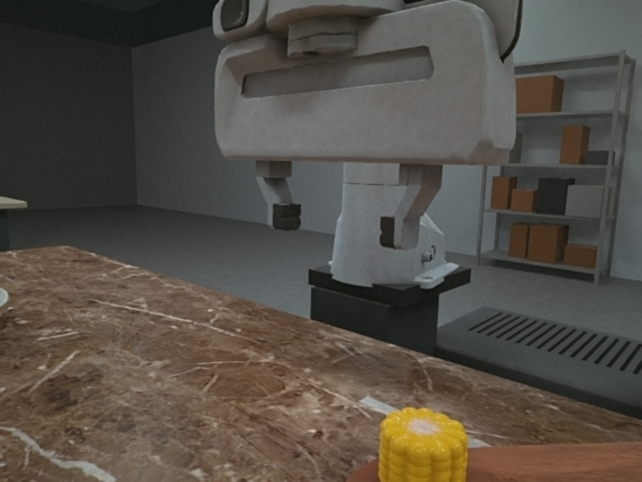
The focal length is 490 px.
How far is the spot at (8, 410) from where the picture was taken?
Roughly 36.1 centimetres.

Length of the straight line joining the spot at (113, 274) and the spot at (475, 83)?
Roughly 71.1 centimetres.

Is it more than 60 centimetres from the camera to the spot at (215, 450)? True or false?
False.

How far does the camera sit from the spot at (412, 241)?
Roughly 26.8 centimetres.

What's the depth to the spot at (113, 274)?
Roughly 78.8 centimetres.

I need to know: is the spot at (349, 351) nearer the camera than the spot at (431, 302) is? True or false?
True.

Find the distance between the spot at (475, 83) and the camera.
Roughly 21.5 centimetres.

